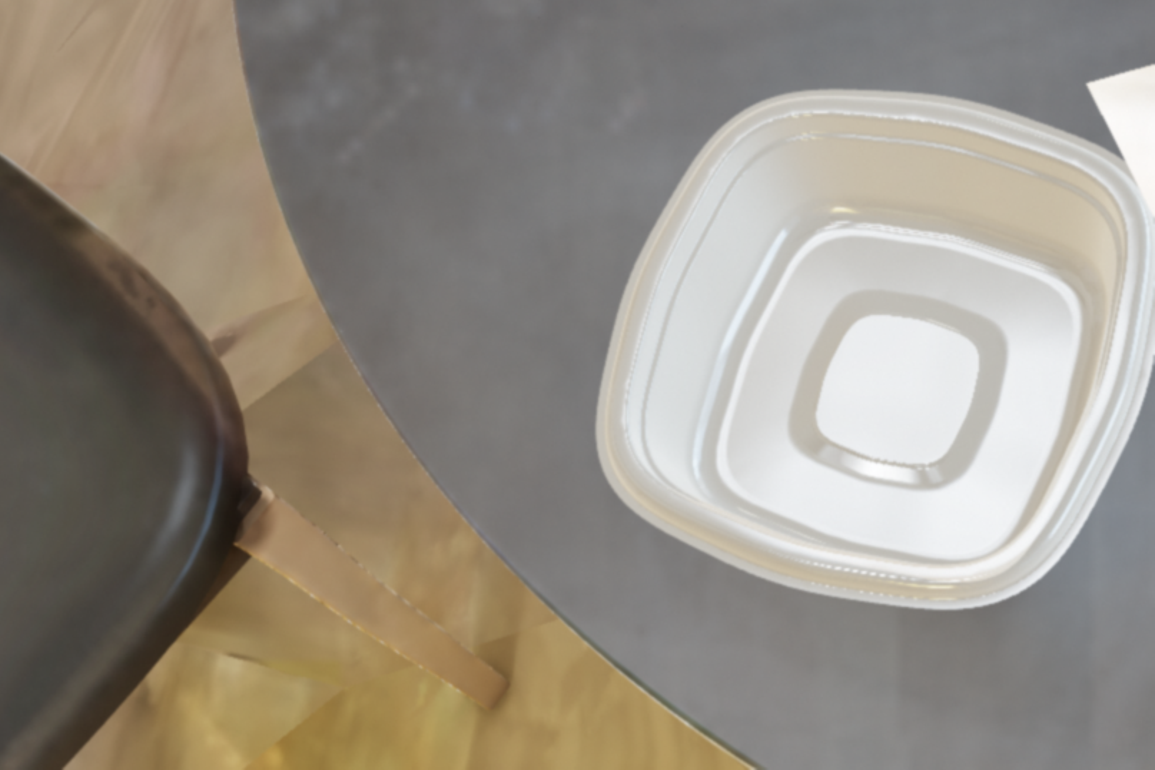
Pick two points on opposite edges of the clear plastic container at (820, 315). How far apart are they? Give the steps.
True size ≈ 17.7 cm
Edge pixels: (628, 281), (1140, 409)
Apparent size = √((1140 − 628)² + (409 − 281)²) = 528 px
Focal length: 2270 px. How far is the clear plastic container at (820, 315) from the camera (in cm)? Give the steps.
Distance = focal length × true size / apparent size = 2270 × 17.7 / 528 = 76.1 cm
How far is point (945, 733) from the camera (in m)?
0.751
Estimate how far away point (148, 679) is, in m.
1.717
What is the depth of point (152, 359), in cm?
126.2
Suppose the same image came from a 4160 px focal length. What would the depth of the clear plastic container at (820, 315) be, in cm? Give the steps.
Distance = focal length × true size / apparent size = 4160 × 17.7 / 528 = 139.5 cm
